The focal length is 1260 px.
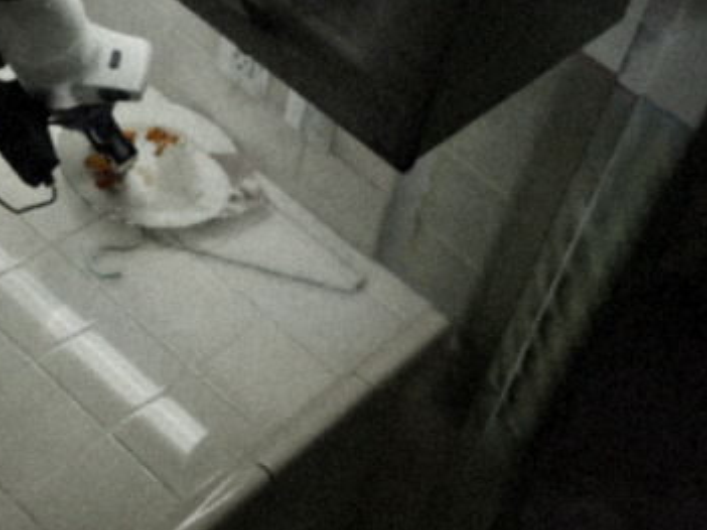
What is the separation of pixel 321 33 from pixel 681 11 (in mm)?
313

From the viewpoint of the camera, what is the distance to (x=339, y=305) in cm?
142.7

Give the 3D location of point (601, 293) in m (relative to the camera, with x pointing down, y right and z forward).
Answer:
(0.028, 0.241, 1.209)

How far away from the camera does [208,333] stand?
53.88 inches

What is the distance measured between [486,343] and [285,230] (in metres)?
0.27

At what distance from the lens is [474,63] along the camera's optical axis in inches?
34.48

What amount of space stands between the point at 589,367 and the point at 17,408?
593 mm

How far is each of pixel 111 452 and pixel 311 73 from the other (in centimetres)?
51.2

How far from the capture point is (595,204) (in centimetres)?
115.8

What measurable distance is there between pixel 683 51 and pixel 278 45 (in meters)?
0.34

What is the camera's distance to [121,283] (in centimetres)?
139.2

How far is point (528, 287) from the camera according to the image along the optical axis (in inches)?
51.23

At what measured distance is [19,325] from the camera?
4.369 feet

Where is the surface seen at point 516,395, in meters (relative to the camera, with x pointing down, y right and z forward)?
(0.144, 0.179, 1.374)

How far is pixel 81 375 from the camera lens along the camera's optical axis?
1.30 m

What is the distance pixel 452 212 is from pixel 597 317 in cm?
21.1

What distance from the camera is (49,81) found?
1.25 m

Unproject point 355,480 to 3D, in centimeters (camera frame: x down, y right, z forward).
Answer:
(28.7, 0.4, 169.3)
